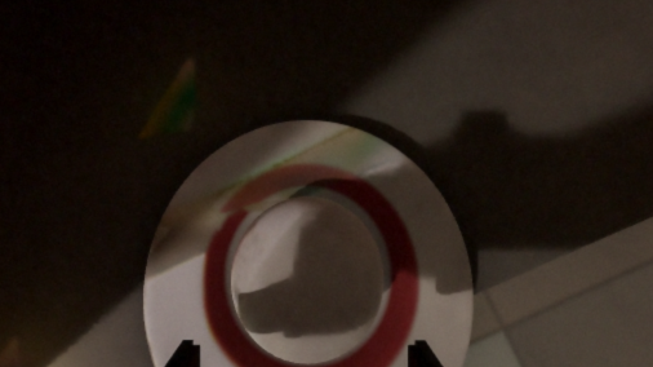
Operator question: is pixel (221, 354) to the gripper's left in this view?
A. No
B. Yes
B. Yes
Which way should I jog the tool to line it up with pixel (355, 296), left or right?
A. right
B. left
A. right
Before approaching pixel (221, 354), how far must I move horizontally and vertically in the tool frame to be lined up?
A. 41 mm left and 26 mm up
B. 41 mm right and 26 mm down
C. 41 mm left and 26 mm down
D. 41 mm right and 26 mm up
C. 41 mm left and 26 mm down
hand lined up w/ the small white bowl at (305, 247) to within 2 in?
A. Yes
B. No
A. Yes
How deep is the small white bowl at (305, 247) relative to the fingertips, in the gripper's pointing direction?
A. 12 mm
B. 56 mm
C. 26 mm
C. 26 mm
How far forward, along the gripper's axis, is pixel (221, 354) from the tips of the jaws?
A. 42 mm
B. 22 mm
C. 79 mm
A. 42 mm
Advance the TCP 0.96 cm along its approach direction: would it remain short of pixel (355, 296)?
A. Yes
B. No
A. Yes
